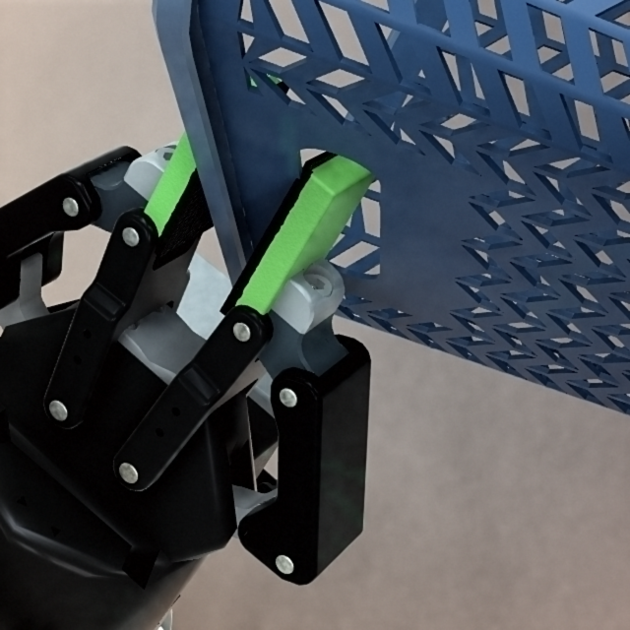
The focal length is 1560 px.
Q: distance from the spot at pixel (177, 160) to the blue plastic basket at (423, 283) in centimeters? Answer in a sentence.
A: My estimate is 6.8 cm.
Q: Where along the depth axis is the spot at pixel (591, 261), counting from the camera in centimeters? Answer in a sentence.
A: I'd say 32.7 cm.
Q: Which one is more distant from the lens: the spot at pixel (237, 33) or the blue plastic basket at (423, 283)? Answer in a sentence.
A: That's the blue plastic basket at (423, 283).
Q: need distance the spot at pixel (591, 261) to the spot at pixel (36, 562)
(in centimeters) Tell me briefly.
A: 17.0 cm or so.
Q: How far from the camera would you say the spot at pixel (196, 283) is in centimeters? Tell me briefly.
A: Around 51.7 cm.
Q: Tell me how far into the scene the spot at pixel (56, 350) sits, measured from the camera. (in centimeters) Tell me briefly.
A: About 40.8 cm from the camera.
